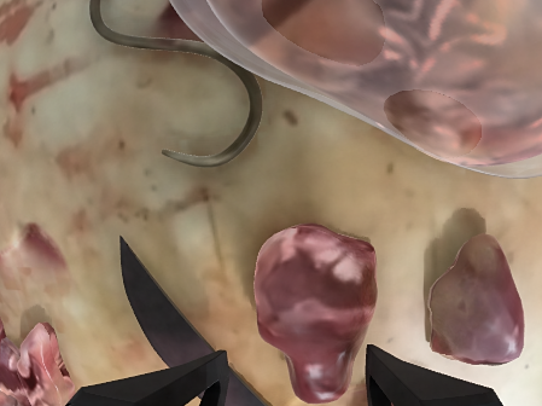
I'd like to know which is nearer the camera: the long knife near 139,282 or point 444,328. point 444,328
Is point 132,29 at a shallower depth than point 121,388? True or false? false
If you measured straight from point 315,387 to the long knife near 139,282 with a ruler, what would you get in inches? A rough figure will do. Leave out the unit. 4
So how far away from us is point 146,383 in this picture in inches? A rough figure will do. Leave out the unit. 4
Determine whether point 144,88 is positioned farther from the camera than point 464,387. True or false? true
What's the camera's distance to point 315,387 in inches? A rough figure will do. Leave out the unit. 6
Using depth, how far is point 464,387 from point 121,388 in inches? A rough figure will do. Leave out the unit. 3
